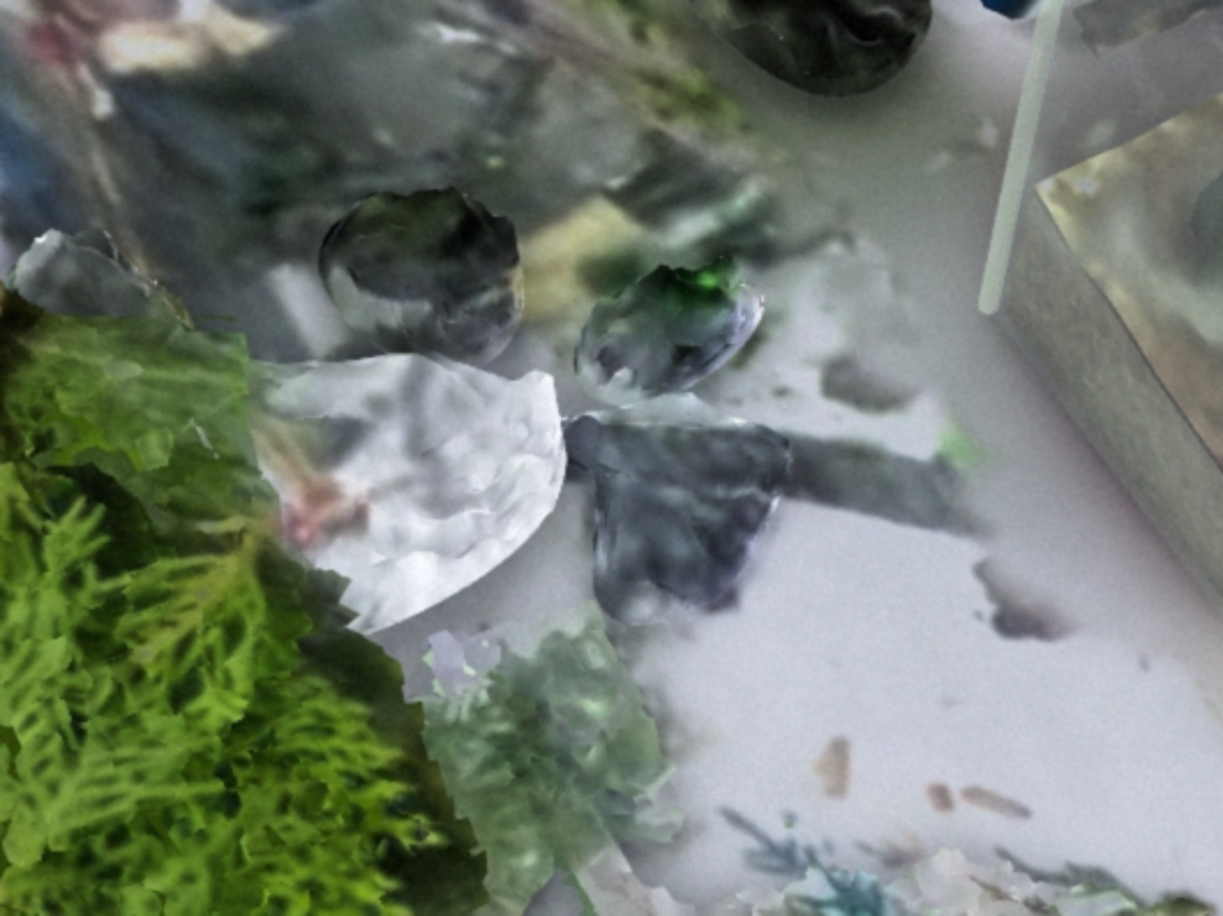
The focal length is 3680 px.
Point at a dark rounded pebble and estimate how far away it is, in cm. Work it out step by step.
Position in the image: (455, 254)
Endpoints: (318, 252), (523, 286)
Size in the image = sqrt((523 - 318)**2 + (286 - 252)**2) = 208 px
True size ~ 3.9 cm
Depth = focal length * true size / size in the image = 3680 * 3.9 / 208 = 69.0 cm
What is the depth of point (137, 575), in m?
0.600
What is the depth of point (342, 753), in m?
0.603
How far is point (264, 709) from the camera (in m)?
0.594
